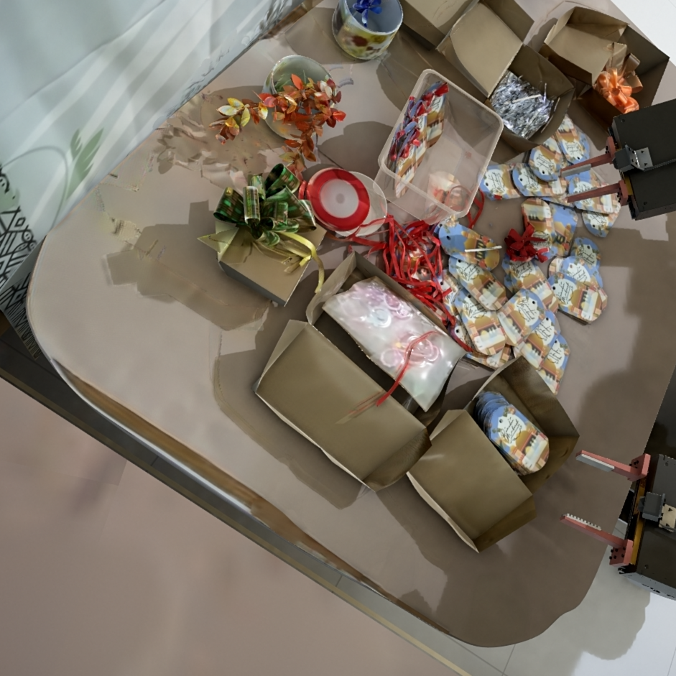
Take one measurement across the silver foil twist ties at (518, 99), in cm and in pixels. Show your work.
Physical size: about 9.7 cm
Edges: (499, 84), (546, 120)
Size in the image = sqrt((546 - 499)^2 + (120 - 84)^2) = 59 px
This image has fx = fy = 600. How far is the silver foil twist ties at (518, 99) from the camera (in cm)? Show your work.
Distance from the camera = focal length * physical size / size in the image = 600 * 9.7 / 59 = 98.6 cm
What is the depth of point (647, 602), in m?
1.40
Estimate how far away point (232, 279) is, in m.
0.74
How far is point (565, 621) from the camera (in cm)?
129.7
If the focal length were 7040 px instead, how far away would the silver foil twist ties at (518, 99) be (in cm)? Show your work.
Distance from the camera = focal length * physical size / size in the image = 7040 * 9.7 / 59 = 1157.4 cm
